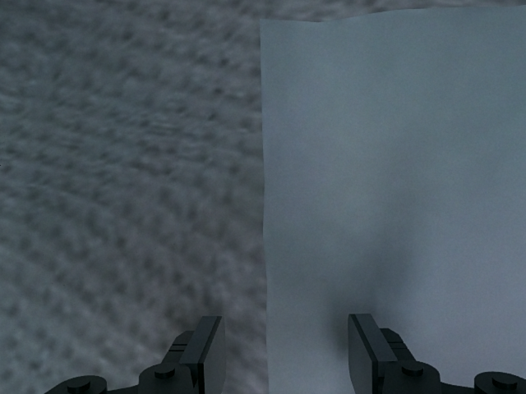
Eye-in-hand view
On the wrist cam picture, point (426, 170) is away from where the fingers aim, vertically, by 6cm up.
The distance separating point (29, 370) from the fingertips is 10cm.
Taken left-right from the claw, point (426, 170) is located 5cm to the right.
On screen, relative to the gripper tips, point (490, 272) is higher.
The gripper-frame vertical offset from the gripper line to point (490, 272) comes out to 2cm up.
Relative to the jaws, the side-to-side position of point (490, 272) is 7cm to the right.
